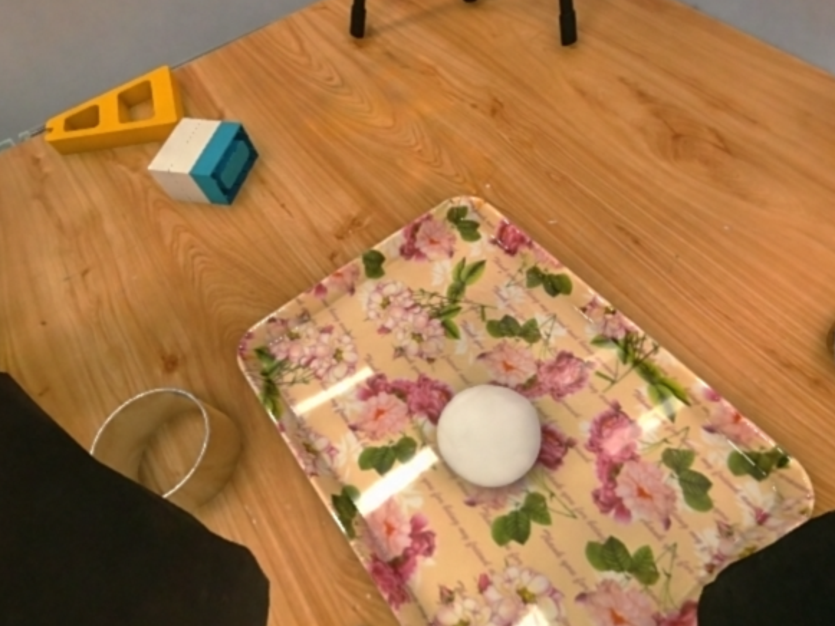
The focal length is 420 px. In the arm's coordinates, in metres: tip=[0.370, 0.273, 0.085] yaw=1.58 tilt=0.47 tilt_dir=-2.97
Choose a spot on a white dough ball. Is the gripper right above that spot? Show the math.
White dough ball: pixel (497, 438)
Where the gripper would land: (479, 563)
Error right in the picture ≈ 0.012 m
Error up in the picture ≈ 0.061 m
Picture right, in the arm's axes = (cos(yaw), sin(yaw)) = (cos(1.58), sin(1.58)) = (-0.009, 1.000)
Picture up, in the arm's axes = (-sin(yaw), cos(yaw)) = (-1.000, -0.009)
Move = error right × picture right + error up × picture up = 0.012 × (-0.009, 1.000) + 0.061 × (-1.000, -0.009) = (-0.061, 0.011) m
Target = tip + move = (0.370, 0.273) + (-0.061, 0.011) = (0.309, 0.284) m
Length of the move = √((-0.061)² + 0.011²) = 0.062 m
Lined up (within 0.02 m)? 0.062 ≥ 0.02, so no
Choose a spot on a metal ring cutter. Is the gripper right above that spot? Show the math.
Metal ring cutter: pixel (141, 414)
Where the gripper would land: (479, 563)
Error right in the picture ≈ -0.209 m
Error up in the picture ≈ 0.085 m
Picture right, in the arm's axes = (cos(yaw), sin(yaw)) = (cos(1.58), sin(1.58)) = (-0.009, 1.000)
Picture up, in the arm's axes = (-sin(yaw), cos(yaw)) = (-1.000, -0.009)
Move = error right × picture right + error up × picture up = -0.209 × (-0.009, 1.000) + 0.085 × (-1.000, -0.009) = (-0.083, -0.210) m
Target = tip + move = (0.370, 0.273) + (-0.083, -0.210) = (0.287, 0.063) m
Length of the move = √((-0.083)² + (-0.210)²) = 0.226 m
Lined up (within 0.02 m)? 0.226 ≥ 0.02, so no
